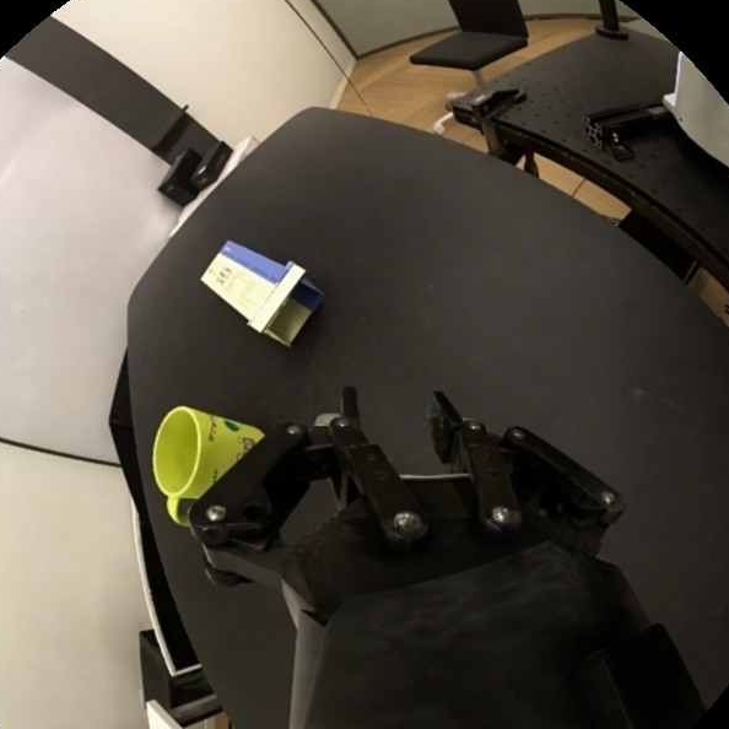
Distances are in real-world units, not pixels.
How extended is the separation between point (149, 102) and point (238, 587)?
1.684 metres

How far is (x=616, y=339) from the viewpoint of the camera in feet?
0.703

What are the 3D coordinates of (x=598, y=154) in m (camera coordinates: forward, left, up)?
(0.250, -0.257, 0.236)

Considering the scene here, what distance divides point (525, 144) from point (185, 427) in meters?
0.522

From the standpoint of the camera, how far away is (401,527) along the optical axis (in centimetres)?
6.9

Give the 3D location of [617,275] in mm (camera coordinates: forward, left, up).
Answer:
(227, -223, 83)

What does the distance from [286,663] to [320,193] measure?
0.600 m

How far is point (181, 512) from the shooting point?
14.41 inches

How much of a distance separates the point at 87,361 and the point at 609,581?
3.952 feet

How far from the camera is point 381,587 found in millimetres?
59

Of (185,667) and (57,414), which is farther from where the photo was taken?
(57,414)

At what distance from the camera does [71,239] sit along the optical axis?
2.390 ft

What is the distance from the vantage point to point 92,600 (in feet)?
2.139

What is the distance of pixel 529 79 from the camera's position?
331 millimetres

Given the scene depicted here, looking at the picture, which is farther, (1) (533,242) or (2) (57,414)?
(2) (57,414)

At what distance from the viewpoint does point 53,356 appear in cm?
69.4
